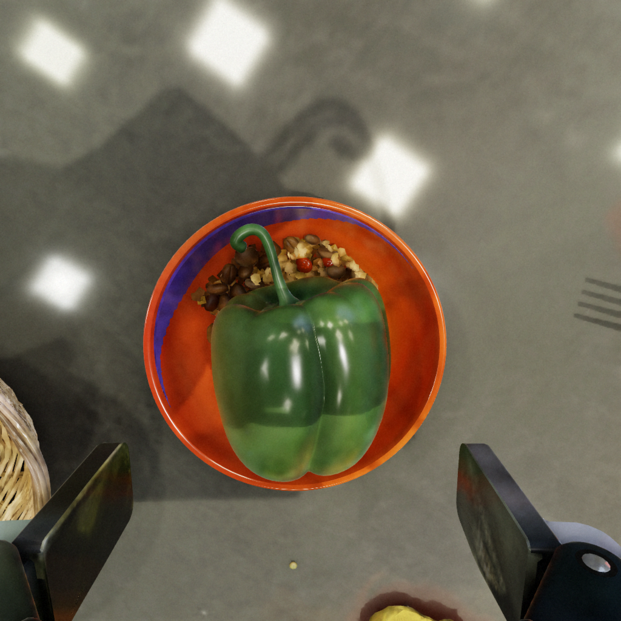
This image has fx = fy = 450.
For the hand to aim right at the green produce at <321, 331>, up or down according to its camera? Answer in JSON.
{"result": "up"}
For the hand to aim right at the bowl at <163, 315>, up or down according to its camera? Answer in JSON.
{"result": "up"}
For the hand to aim right at the point at <298, 537>, up or down according to its camera? Answer in JSON.
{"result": "down"}
For the hand to aim right at the point at <14, 20>, up or down according to its camera? Answer in JSON.
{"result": "up"}
